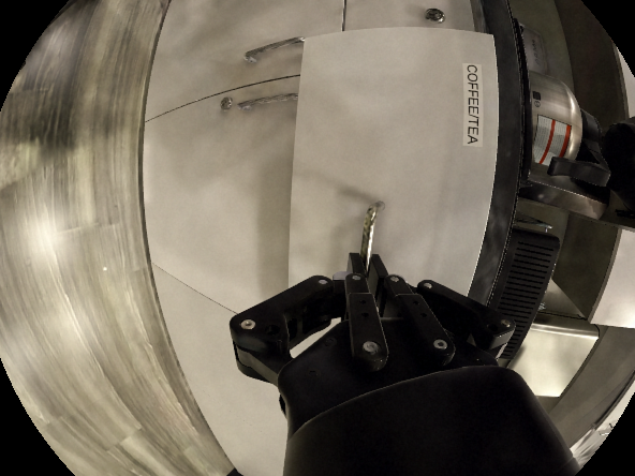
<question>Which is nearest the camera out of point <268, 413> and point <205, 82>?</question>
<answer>Going with point <205, 82>.</answer>
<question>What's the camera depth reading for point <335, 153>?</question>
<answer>Approximately 0.177 m.</answer>
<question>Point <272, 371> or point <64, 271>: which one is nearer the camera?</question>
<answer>Point <272, 371>, I think.</answer>
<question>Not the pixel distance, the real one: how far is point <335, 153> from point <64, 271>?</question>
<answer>Straight line: 0.727 m.</answer>
